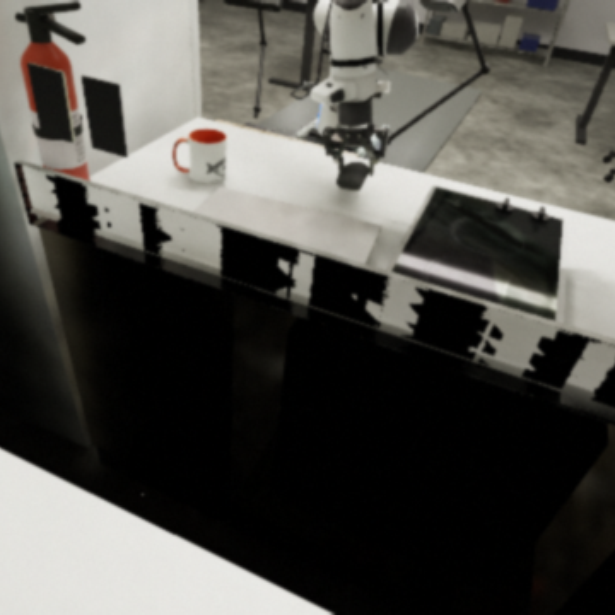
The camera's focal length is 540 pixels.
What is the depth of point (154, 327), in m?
1.11
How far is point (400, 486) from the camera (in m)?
1.17
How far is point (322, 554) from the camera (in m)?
1.38
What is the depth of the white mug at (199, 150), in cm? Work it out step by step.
Real size ≈ 12.3 cm
Edge pixels: (199, 129), (199, 184)
Apparent size = 184 − 129 = 55 px
Distance from the camera = focal length × real size ÷ apparent size = 540 × 12.3 ÷ 55 = 120.8 cm
